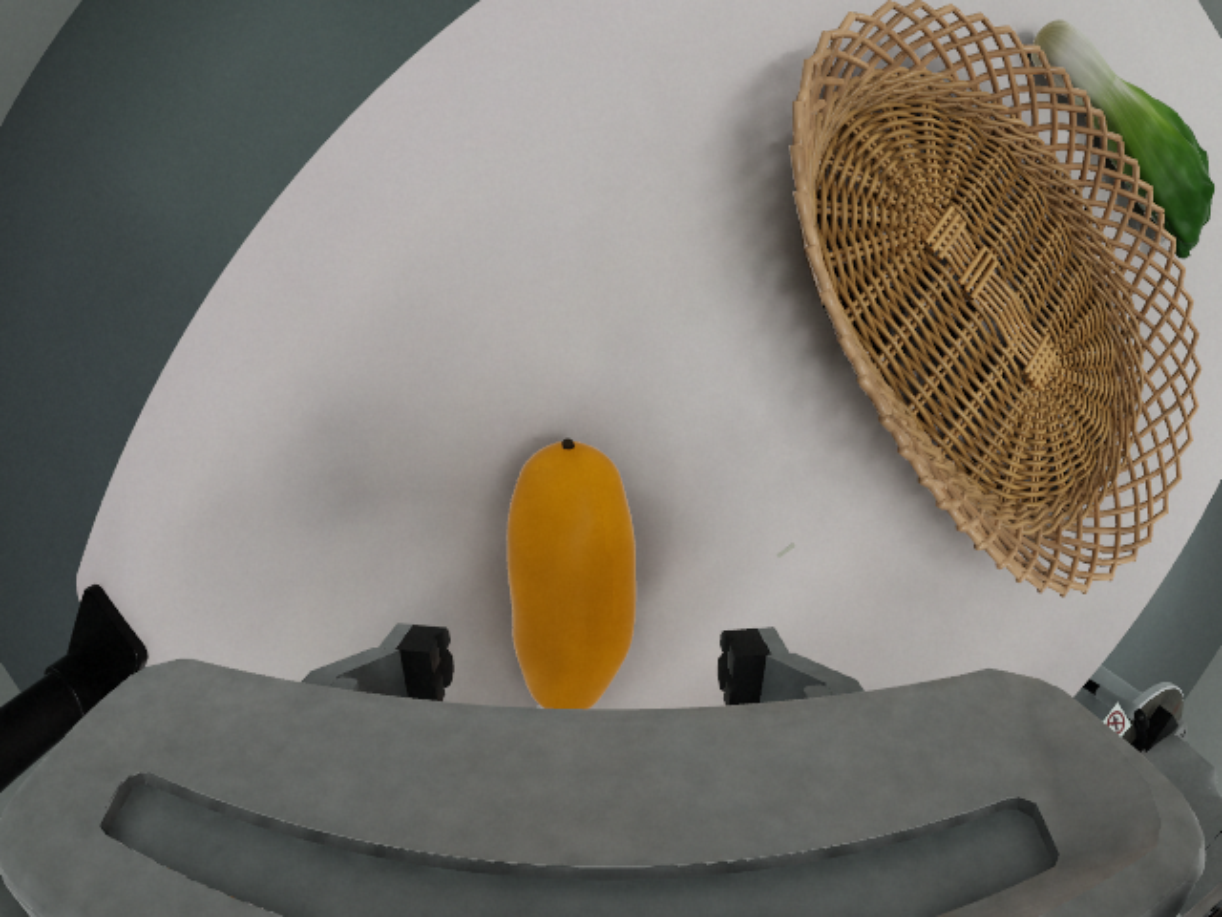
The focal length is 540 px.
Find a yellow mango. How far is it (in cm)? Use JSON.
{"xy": [560, 602], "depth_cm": 20.2}
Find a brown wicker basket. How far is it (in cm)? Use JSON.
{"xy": [1089, 392], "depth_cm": 22.9}
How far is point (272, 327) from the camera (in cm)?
22.4
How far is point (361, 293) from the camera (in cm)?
22.3
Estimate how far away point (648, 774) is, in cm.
7.3
